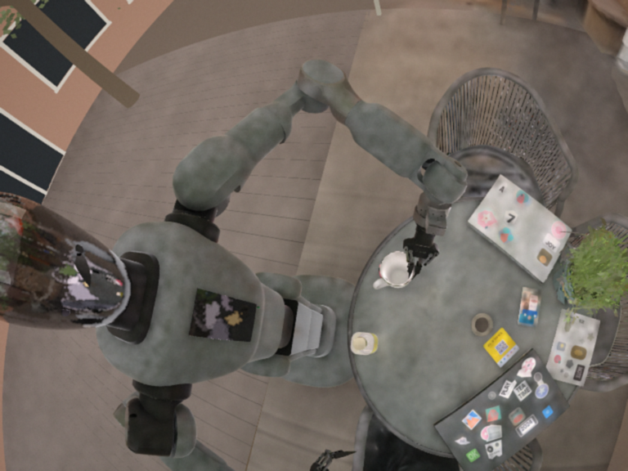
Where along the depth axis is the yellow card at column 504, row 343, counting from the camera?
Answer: 71.1 centimetres, roughly.
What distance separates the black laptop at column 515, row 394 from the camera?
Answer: I'd estimate 62.9 centimetres.
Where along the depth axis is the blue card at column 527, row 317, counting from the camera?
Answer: 71.0 centimetres, roughly.
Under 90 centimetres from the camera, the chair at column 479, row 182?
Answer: no
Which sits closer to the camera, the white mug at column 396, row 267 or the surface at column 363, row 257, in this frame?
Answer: The nearer one is the white mug at column 396, row 267.
